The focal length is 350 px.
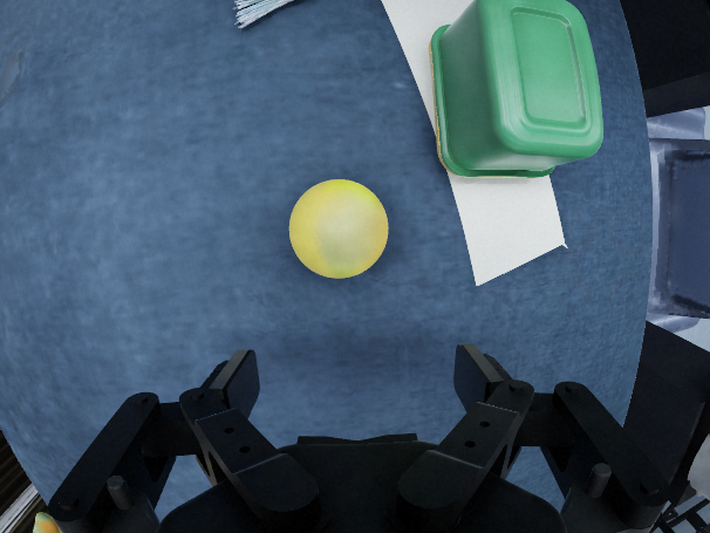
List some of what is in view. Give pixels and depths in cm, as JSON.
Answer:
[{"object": "green lidded container", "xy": [518, 122], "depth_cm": 11.9}, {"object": "yellow ball", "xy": [340, 241], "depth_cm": 15.5}]

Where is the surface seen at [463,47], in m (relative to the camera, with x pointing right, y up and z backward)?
(0.049, 0.100, -0.135)

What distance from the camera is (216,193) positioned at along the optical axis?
0.654ft

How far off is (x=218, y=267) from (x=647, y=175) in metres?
0.310

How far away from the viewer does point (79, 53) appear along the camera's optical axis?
0.579 ft

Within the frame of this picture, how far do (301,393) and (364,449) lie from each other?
0.155 m

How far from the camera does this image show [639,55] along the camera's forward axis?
0.290 meters

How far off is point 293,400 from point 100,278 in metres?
0.164

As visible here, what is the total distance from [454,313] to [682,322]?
804mm

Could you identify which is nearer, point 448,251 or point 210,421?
point 210,421

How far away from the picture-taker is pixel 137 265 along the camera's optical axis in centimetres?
20.7

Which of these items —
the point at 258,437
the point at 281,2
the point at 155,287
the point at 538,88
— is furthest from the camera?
the point at 155,287

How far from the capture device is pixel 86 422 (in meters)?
0.234

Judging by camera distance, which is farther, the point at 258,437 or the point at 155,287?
the point at 155,287

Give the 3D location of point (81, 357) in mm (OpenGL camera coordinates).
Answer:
(-222, -74, -221)

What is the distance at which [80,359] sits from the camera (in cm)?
22.2

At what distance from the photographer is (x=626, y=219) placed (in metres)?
0.202

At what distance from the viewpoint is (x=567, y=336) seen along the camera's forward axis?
0.218 meters
